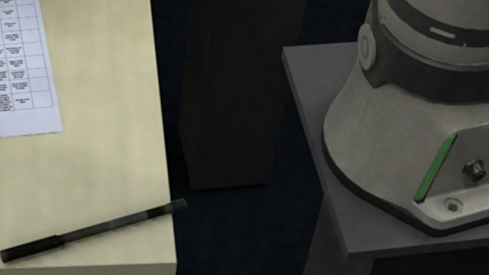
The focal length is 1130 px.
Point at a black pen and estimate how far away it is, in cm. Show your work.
Position in the image: (88, 231)
Endpoints: (0, 257), (186, 203)
Size in the image = sqrt((186 - 0)^2 + (257 - 203)^2) = 194 px
True size ≈ 15.0 cm
Distance from the camera = focal length * true size / size in the image = 1130 * 15.0 / 194 = 87.4 cm
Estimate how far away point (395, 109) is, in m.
0.84
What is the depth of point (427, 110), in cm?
82.9
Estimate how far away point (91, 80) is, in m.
0.96
